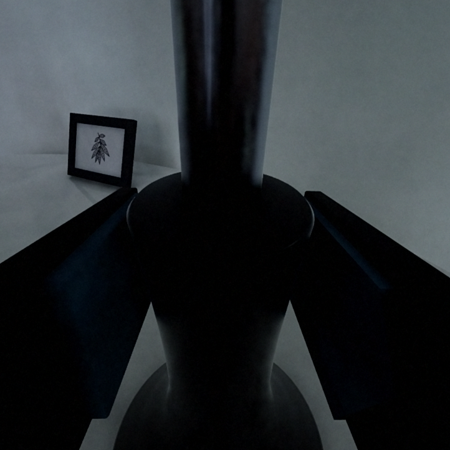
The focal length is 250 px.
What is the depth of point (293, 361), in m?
0.20
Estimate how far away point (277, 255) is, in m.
0.04
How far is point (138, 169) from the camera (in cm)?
53.7
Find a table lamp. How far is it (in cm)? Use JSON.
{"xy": [232, 223], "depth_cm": 4.1}
